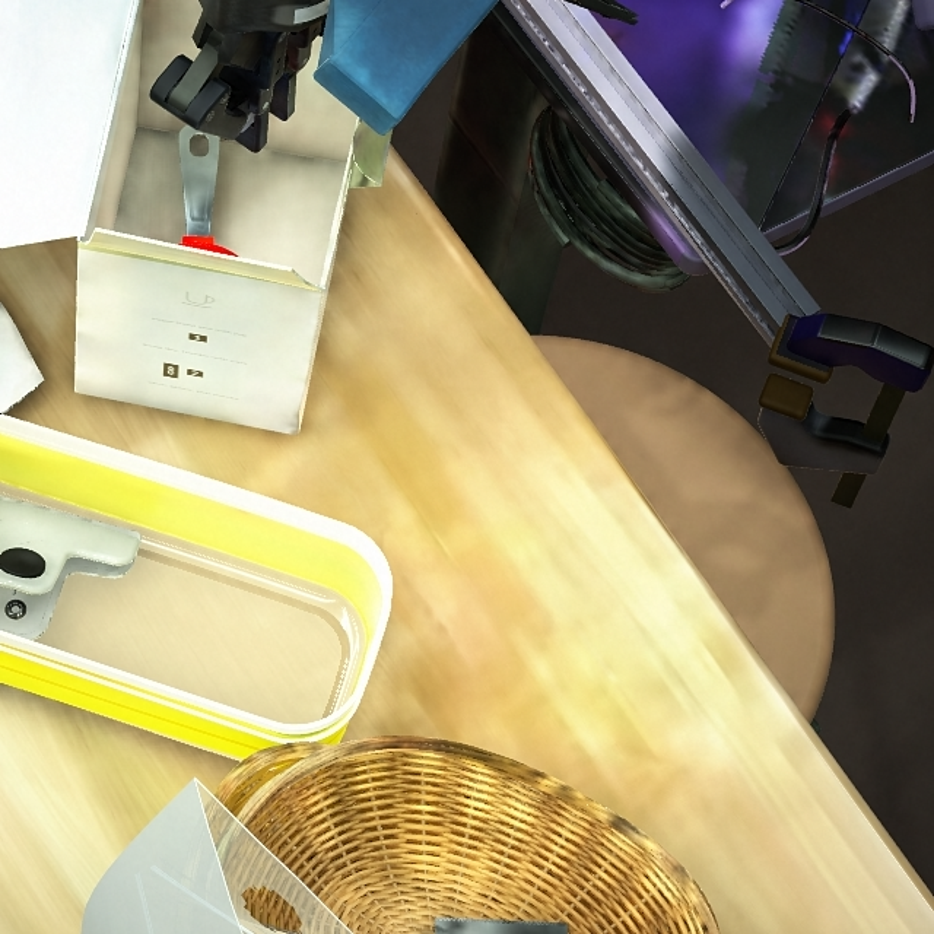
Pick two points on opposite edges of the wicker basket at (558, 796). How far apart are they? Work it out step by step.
True size ~ 7.9 cm
Edges: (477, 747), (477, 919)
Apparent size = 919 - 747 = 172 px
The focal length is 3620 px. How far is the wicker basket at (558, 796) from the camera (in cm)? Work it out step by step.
Depth = focal length * true size / apparent size = 3620 * 7.9 / 172 = 166.3 cm
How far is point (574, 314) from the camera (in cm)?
289.8
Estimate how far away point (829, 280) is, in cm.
293.9
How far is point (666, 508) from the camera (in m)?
2.12
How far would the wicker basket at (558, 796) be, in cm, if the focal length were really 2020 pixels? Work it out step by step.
Depth = focal length * true size / apparent size = 2020 * 7.9 / 172 = 92.8 cm
